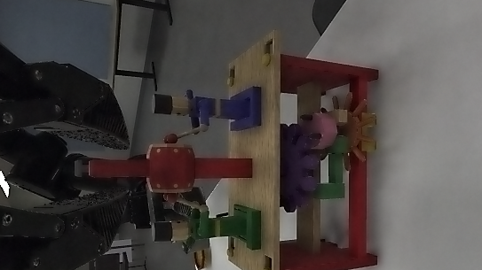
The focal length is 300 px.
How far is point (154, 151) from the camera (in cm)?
21.7
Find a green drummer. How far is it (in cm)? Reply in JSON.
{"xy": [231, 228], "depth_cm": 24.1}
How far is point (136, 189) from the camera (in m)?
0.55
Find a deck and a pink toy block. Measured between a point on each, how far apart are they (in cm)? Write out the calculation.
Deck: pixel (248, 182), depth ~ 25.4 cm
Pink toy block: pixel (320, 136), depth ~ 23.4 cm
Gap across the image ~ 6.4 cm
Depth gap = 25.4 - 23.4 = 2.0 cm
Distance = sqrt(gap across the image**2 + depth gap**2) = sqrt(6.4**2 + 2.0**2) = 6.7 cm
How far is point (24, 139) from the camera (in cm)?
63.3
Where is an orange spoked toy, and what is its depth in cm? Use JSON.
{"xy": [353, 141], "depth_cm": 24.3}
